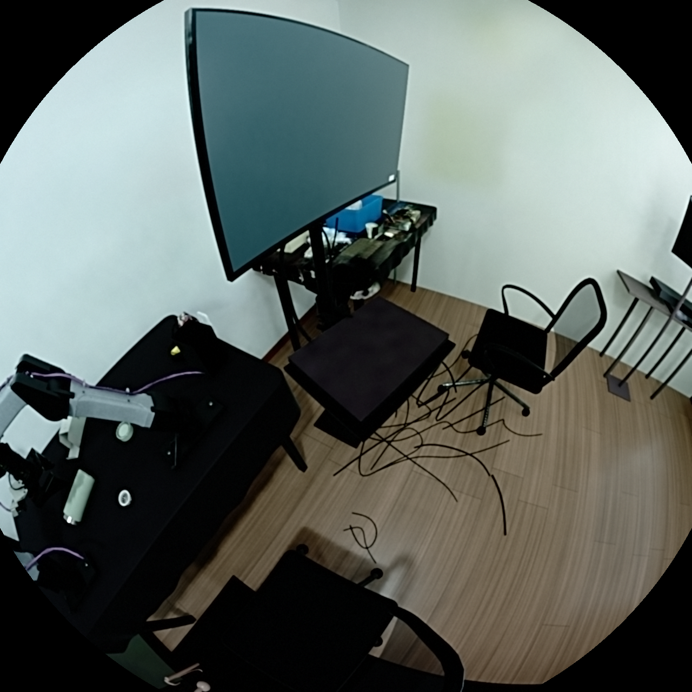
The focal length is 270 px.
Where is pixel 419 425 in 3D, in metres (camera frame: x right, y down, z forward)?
(0.395, 0.427, 1.373)

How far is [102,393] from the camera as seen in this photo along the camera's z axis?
1.221 feet

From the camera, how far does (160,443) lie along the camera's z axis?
1.887 feet

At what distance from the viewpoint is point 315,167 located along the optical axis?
363mm

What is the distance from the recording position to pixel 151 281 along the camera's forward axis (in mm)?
867

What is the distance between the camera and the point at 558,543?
782 millimetres

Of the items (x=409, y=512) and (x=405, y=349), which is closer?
(x=405, y=349)

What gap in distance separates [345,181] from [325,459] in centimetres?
121.7

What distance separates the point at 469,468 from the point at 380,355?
39.52 inches

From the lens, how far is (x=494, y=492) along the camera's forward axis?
105.7cm

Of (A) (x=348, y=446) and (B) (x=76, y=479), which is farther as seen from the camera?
(A) (x=348, y=446)

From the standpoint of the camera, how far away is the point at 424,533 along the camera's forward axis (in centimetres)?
97.8

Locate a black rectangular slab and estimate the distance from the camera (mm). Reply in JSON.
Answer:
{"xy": [388, 344], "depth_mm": 603}

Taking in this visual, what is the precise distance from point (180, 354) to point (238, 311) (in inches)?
25.98

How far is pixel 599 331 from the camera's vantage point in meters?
0.658

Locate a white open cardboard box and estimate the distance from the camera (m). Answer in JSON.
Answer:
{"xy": [67, 434], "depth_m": 0.532}

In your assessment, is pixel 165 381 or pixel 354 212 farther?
pixel 354 212

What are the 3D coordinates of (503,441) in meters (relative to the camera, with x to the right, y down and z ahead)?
(0.864, 0.526, 1.238)

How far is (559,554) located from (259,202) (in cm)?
174.9
